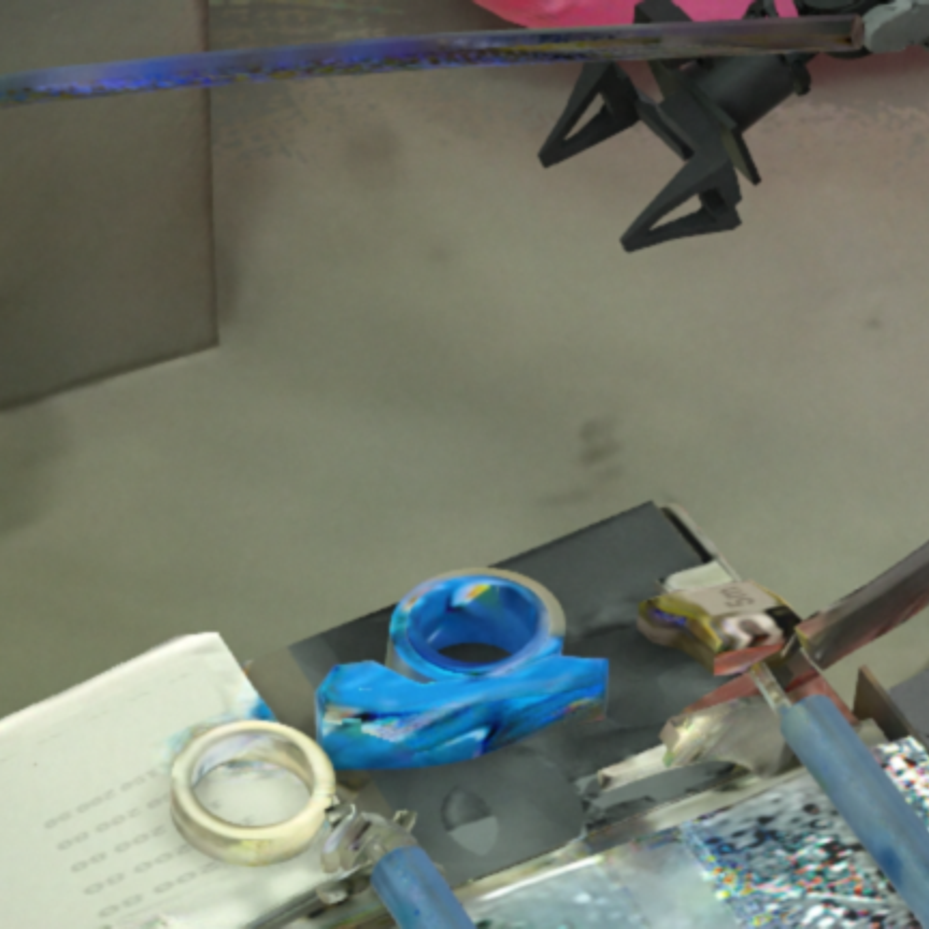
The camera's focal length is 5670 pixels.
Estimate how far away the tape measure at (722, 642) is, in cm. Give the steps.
True size ≈ 5.7 cm
Edges: (715, 585), (727, 675)
Apparent size = √((727 − 715)² + (675 − 585)²) = 91 px
Depth = focal length × true size / apparent size = 5670 × 5.7 / 91 = 355.2 cm
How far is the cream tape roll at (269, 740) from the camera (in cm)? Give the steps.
True size ≈ 9.9 cm
Edges: (169, 793), (335, 793)
Apparent size = 335 − 169 = 166 px
Depth = focal length × true size / apparent size = 5670 × 9.9 / 166 = 338.2 cm
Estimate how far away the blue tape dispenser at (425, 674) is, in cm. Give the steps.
True size ≈ 16.6 cm
Edges: (316, 708), (565, 633)
Apparent size = √((565 − 316)² + (708 − 633)²) = 260 px
Depth = focal length × true size / apparent size = 5670 × 16.6 / 260 = 362.0 cm
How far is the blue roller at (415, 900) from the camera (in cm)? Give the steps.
True size ≈ 3.6 cm
Edges: (393, 915), (445, 881)
Apparent size = √((445 − 393)² + (915 − 881)²) = 62 px
Depth = focal length × true size / apparent size = 5670 × 3.6 / 62 = 329.2 cm
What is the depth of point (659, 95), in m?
5.089
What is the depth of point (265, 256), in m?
4.908
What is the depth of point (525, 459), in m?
4.760
